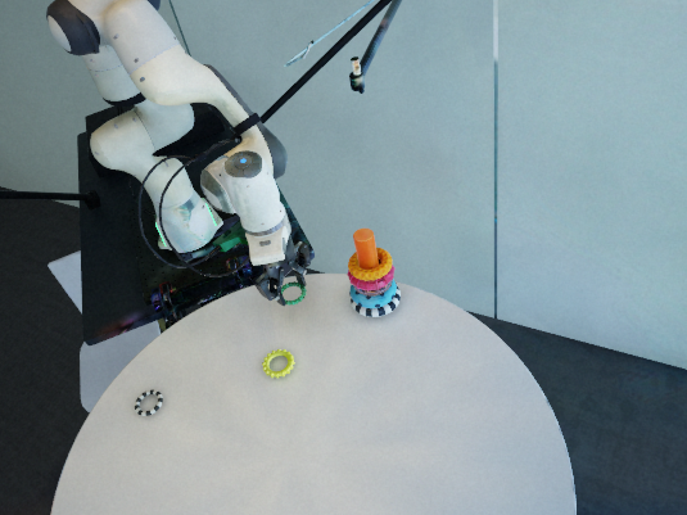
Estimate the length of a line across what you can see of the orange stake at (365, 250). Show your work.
Actual size ≈ 8.5 cm
Endpoints: (362, 228), (369, 269)
Size in the image = √((369 − 362)² + (269 − 228)²) = 42 px
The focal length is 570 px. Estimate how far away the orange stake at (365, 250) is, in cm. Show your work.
Depth = focal length × actual size / size in the image = 570 × 8.5 / 42 = 115.4 cm
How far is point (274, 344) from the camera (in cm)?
122.1
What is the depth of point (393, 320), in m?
1.188
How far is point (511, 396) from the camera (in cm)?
100.2
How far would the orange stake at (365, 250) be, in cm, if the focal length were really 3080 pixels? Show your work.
Depth = focal length × actual size / size in the image = 3080 × 8.5 / 42 = 623.3 cm
